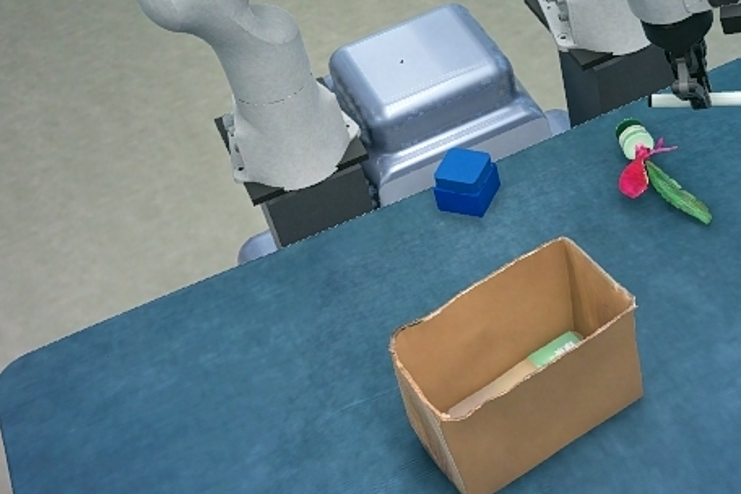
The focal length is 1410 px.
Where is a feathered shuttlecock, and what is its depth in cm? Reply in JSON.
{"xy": [634, 138], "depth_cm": 182.9}
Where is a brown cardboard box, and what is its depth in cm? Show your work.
Location: (463, 358)
Opposite edges: (414, 430), (630, 293)
Size in pixels = sqrt((630 - 414)**2 + (430 - 293)**2) = 256 px
True size ~ 27.6 cm
Distance = focal length * true size / size in pixels = 1410 * 27.6 / 256 = 152.0 cm
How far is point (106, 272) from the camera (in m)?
3.001
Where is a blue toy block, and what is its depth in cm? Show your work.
Location: (459, 168)
Opposite edges: (461, 214), (472, 149)
Size in pixels = sqrt((472 - 461)**2 + (214 - 149)**2) = 66 px
True size ~ 8.5 cm
Distance = focal length * true size / size in pixels = 1410 * 8.5 / 66 = 181.6 cm
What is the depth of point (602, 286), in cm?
151.6
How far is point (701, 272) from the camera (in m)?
1.690
